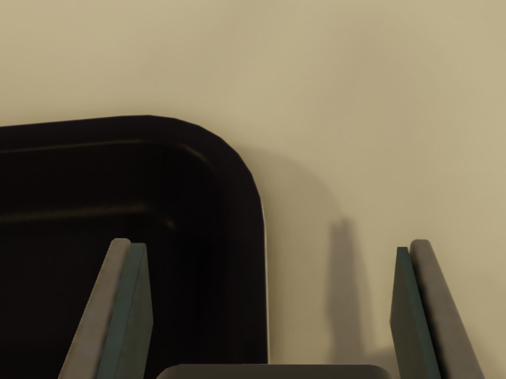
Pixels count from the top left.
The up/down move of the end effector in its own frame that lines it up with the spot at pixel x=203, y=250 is 1.0 inches down.
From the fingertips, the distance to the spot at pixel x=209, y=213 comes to 2.2 inches.
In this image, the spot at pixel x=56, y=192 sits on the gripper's left.
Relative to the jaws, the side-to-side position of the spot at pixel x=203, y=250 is 0.7 inches to the left.
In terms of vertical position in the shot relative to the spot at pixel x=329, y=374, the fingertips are further up.
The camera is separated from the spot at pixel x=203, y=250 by 8.4 inches.
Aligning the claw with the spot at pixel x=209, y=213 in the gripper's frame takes 0.6 inches to the left and 0.7 inches down.
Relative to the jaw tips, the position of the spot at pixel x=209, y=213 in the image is higher.
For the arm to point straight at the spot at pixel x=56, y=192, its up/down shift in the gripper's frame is 0.8 inches down.
